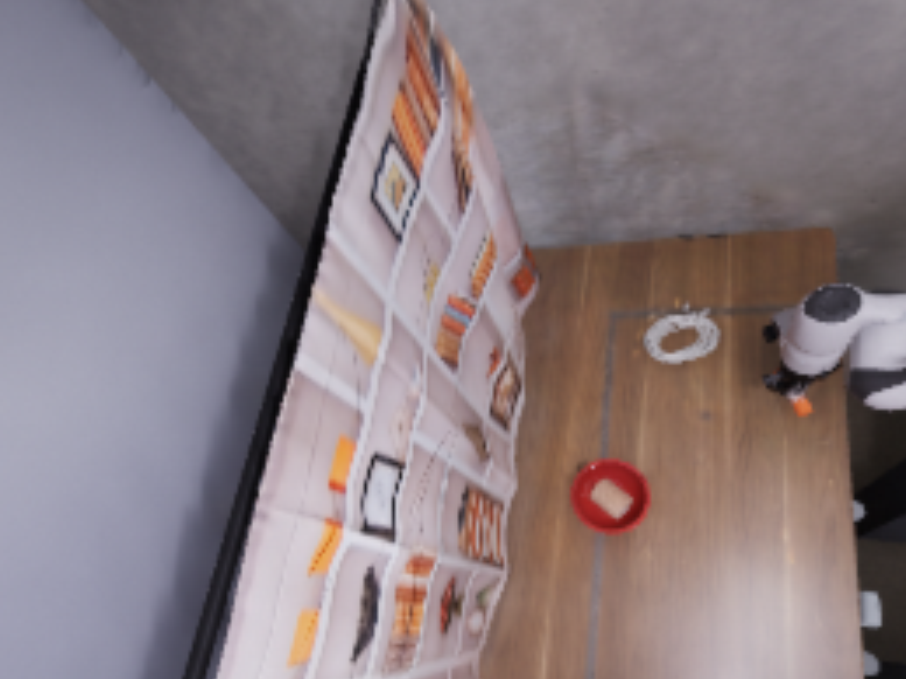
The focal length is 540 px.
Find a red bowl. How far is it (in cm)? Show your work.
Location: (631, 484)
Edges: (570, 497), (650, 497)
Apparent span = 650 - 570 = 80 px
True span ~ 17.2 cm
Depth = focal length * true span / apparent span = 540 * 17.2 / 80 = 116.1 cm
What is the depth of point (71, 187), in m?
1.176
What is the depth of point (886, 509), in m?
1.515
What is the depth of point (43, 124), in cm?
112.4
